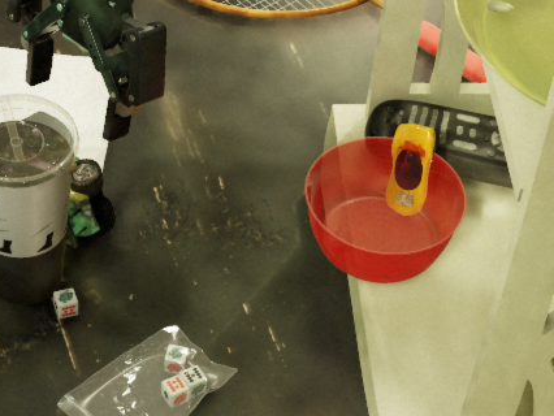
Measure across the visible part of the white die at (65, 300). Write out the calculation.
Real span ≈ 2.1 cm
Edge pixels: (63, 289), (69, 316)
Span in pixels = √((69 − 63)² + (316 − 289)²) = 28 px
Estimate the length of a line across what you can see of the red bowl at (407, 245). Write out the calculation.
Real span ≈ 11.7 cm
Edge pixels: (305, 183), (452, 236)
Span in pixels = √((452 − 305)² + (236 − 183)²) = 156 px
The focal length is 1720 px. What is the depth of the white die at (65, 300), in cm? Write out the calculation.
Distance = focal length × real span ÷ span in pixels = 1720 × 2.1 ÷ 28 = 129.0 cm
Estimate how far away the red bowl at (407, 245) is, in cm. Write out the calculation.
Distance = focal length × real span ÷ span in pixels = 1720 × 11.7 ÷ 156 = 129.0 cm
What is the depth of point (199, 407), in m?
1.285
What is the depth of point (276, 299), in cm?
136.1
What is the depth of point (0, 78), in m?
1.514
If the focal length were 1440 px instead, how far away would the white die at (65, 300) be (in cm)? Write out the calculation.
Distance = focal length × real span ÷ span in pixels = 1440 × 2.1 ÷ 28 = 108.0 cm
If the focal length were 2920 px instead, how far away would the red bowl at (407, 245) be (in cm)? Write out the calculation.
Distance = focal length × real span ÷ span in pixels = 2920 × 11.7 ÷ 156 = 219.0 cm
